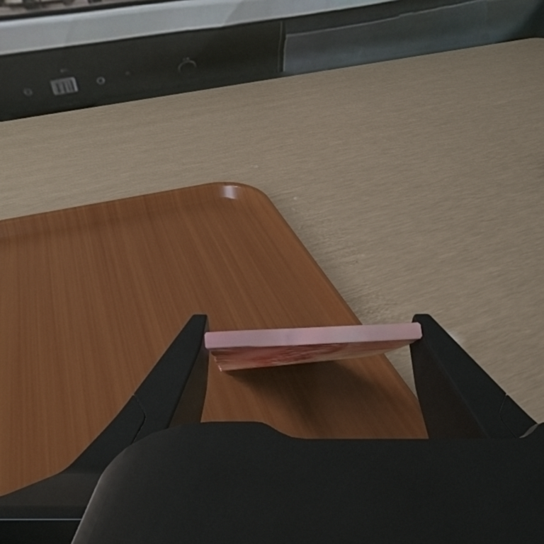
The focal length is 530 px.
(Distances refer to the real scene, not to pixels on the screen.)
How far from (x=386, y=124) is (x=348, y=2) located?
0.661 ft

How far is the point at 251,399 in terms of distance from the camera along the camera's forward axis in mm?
272

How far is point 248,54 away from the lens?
2.163 feet

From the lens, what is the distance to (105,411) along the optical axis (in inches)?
10.51

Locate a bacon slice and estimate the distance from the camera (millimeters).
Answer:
(319, 347), 142 millimeters

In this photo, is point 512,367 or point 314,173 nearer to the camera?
point 512,367

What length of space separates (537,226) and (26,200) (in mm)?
408

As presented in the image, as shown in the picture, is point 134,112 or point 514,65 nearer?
point 134,112

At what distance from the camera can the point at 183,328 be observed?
0.140 m

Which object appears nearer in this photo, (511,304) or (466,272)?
(511,304)

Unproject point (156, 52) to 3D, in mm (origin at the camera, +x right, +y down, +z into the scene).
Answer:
(-131, -248, 603)

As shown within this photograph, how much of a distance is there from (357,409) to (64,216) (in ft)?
0.858

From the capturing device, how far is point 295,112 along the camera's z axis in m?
0.589

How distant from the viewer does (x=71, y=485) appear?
0.091 meters

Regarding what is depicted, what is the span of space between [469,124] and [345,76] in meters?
0.195

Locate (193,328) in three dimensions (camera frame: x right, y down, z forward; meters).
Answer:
(-0.021, 0.015, 0.140)

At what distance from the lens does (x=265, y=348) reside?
136 mm

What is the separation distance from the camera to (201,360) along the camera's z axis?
0.136m
